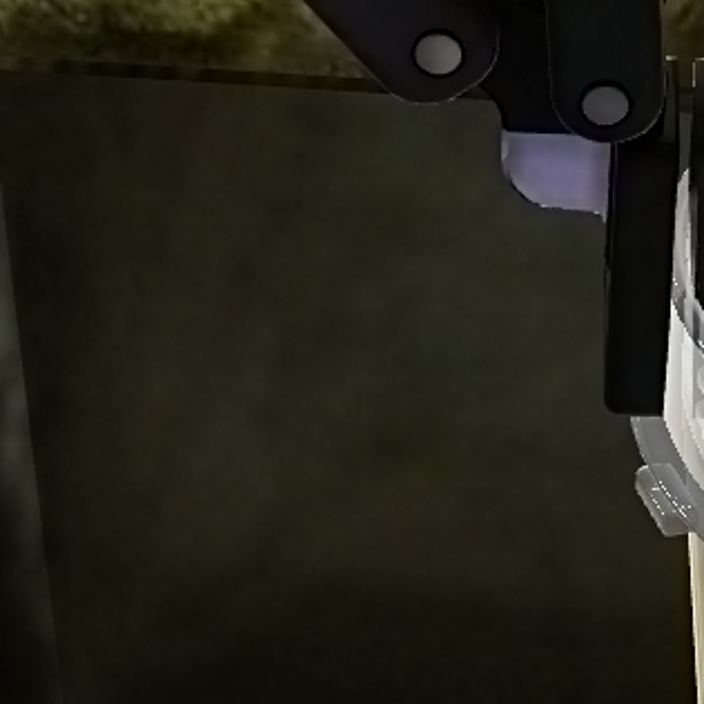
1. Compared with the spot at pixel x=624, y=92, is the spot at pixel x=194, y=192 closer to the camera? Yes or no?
No
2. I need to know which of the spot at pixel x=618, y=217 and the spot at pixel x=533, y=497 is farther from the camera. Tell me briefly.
That's the spot at pixel x=533, y=497.
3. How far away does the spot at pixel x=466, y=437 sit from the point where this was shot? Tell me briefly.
0.465 metres, roughly.
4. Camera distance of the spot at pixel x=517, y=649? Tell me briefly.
Its depth is about 0.487 metres.
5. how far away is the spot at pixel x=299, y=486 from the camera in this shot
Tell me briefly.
Depth: 0.476 metres.
